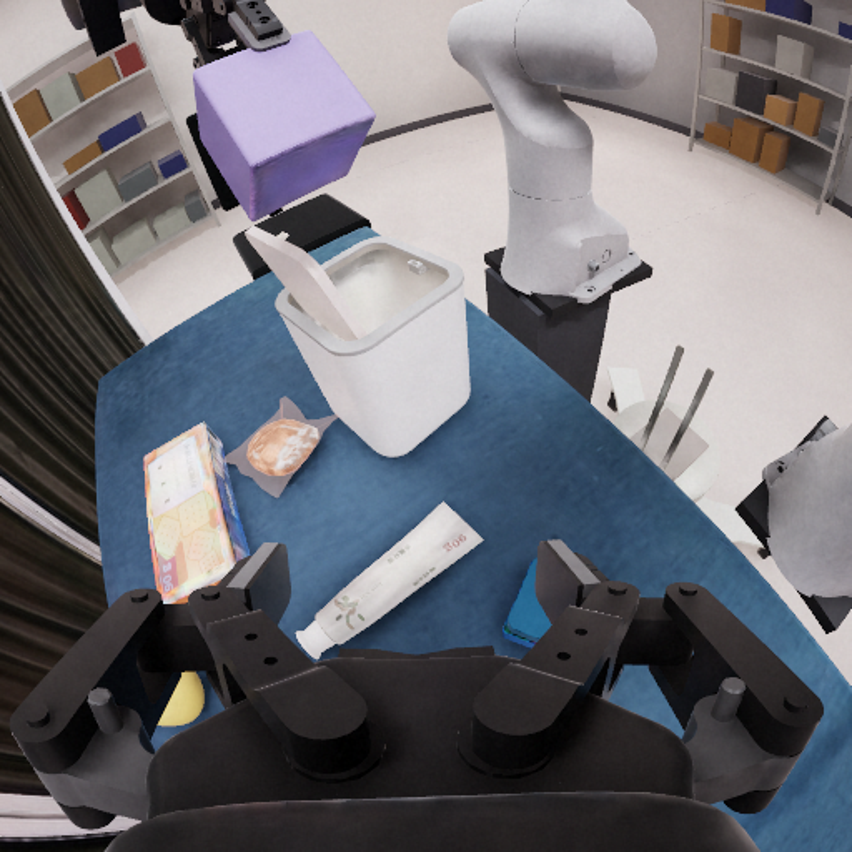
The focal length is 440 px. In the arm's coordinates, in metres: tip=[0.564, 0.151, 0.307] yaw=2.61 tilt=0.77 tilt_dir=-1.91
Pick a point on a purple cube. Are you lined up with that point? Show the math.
Purple cube: pixel (312, 113)
Where the gripper would land if lowered straight down: (462, 648)
Offset right in the image ≈ -0.030 m
Offset up in the image ≈ 0.171 m
Image right, in the arm's axes = (cos(yaw), sin(yaw)) = (cos(2.61), sin(2.61)) = (-0.862, 0.507)
Image up, in the arm's axes = (-sin(yaw), cos(yaw)) = (-0.507, -0.862)
Move = offset right × image right + offset up × image up = -0.030 × (-0.862, 0.507) + 0.171 × (-0.507, -0.862) = (-0.061, -0.163) m
New position = tip + move = (0.564, 0.151) + (-0.061, -0.163) = (0.503, -0.012) m
Distance to move = √((-0.061)² + (-0.163)²) = 0.174 m
Lined up (within 0.02 m)? 0.174 ≥ 0.02, so no
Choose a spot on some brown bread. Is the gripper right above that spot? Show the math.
Brown bread: pixel (282, 440)
Where the gripper would land if lowered straight down: (462, 648)
Offset right in the image ≈ -0.182 m
Offset up in the image ≈ 0.218 m
Image right, in the arm's axes = (cos(yaw), sin(yaw)) = (cos(2.61), sin(2.61)) = (-0.862, 0.507)
Image up, in the arm's axes = (-sin(yaw), cos(yaw)) = (-0.507, -0.862)
Move = offset right × image right + offset up × image up = -0.182 × (-0.862, 0.507) + 0.218 × (-0.507, -0.862) = (0.046, -0.280) m
New position = tip + move = (0.564, 0.151) + (0.046, -0.280) = (0.610, -0.129) m
Distance to move = √(0.046² + (-0.280)²) = 0.284 m
Lined up (within 0.02 m)? 0.284 ≥ 0.02, so no
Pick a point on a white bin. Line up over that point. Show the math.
White bin: pixel (371, 293)
Where the gripper would land if lowered straight down: (462, 648)
Offset right in the image ≈ -0.068 m
Offset up in the image ≈ 0.350 m
Image right, in the arm's axes = (cos(yaw), sin(yaw)) = (cos(2.61), sin(2.61)) = (-0.862, 0.507)
Image up, in the arm's axes = (-sin(yaw), cos(yaw)) = (-0.507, -0.862)
Move = offset right × image right + offset up × image up = -0.068 × (-0.862, 0.507) + 0.350 × (-0.507, -0.862) = (-0.119, -0.336) m
New position = tip + move = (0.564, 0.151) + (-0.119, -0.336) = (0.445, -0.185) m
Distance to move = √((-0.119)² + (-0.336)²) = 0.356 m
Lined up already (within 0.02 m)? 0.356 ≥ 0.02, so no
